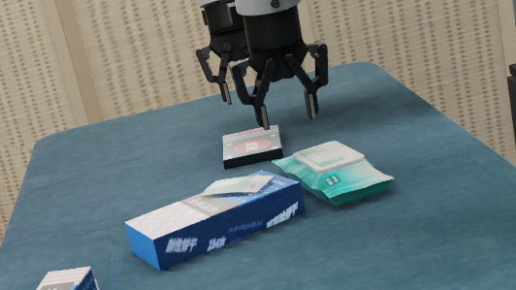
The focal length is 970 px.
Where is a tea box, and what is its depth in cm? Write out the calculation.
Location: (237, 155)
Edge pixels: (223, 152), (281, 140)
Span in the image = √((281 - 223)² + (152 - 140)²) = 59 px
Real span ≈ 9.4 cm
Distance = focal length × real span / span in the image = 970 × 9.4 / 59 = 154.5 cm
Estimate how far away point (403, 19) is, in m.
2.29
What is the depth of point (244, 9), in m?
1.29
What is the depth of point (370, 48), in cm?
231.5
